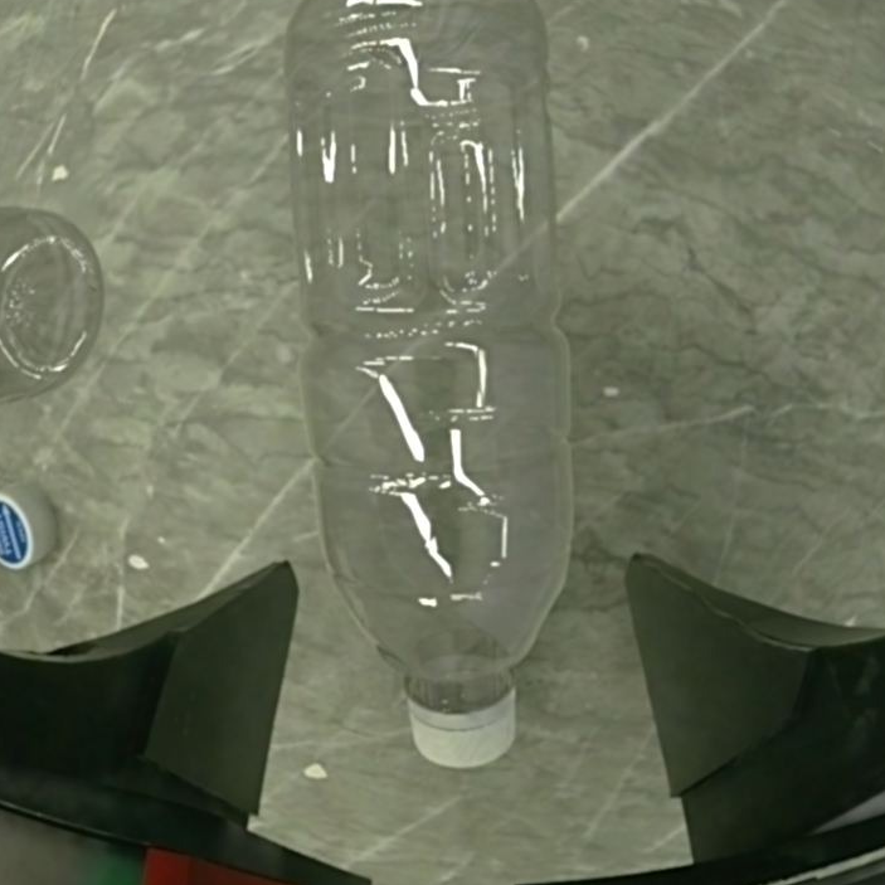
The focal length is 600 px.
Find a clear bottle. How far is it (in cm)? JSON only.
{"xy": [403, 363], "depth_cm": 10.9}
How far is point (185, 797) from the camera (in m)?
0.09
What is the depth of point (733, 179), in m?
0.16
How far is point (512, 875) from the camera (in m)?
0.23
